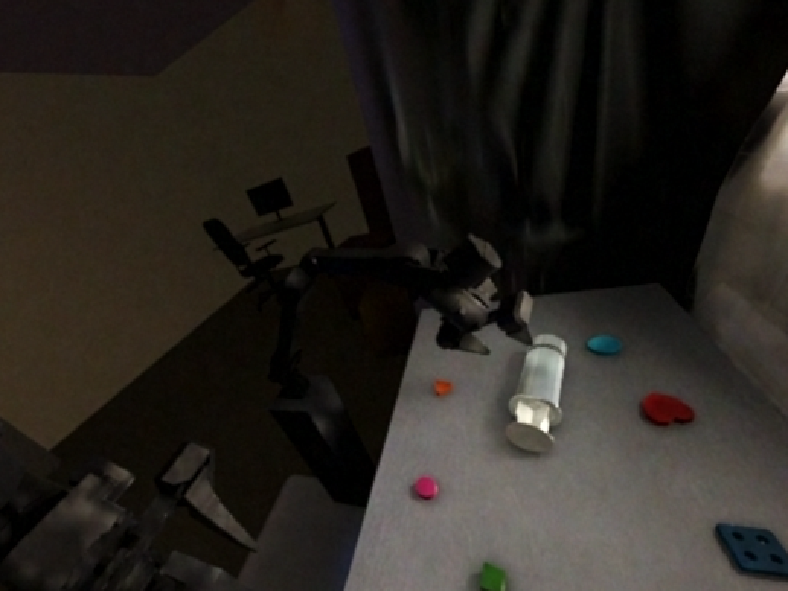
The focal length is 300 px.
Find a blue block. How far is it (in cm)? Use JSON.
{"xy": [765, 565], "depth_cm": 33.7}
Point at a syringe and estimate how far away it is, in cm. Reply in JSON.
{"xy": [531, 404], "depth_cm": 54.4}
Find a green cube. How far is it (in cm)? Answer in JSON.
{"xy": [496, 576], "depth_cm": 39.3}
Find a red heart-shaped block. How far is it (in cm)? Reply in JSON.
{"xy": [679, 413], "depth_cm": 48.9}
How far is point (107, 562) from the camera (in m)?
0.21
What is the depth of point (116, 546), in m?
0.23
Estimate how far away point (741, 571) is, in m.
0.35
